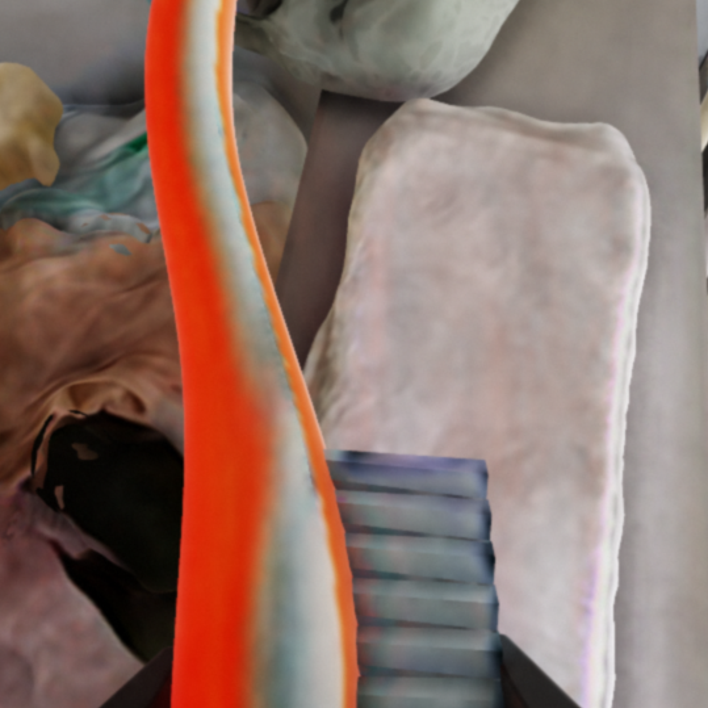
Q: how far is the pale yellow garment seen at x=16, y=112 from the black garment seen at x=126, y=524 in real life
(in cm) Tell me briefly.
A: It comes to 17.9cm.
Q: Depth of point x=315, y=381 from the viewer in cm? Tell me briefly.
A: Point x=315, y=381 sits about 24.1cm away.
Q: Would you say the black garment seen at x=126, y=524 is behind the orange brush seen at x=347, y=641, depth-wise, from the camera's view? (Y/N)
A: Y
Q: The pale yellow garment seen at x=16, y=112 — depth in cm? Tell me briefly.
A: Maybe 34.9cm.
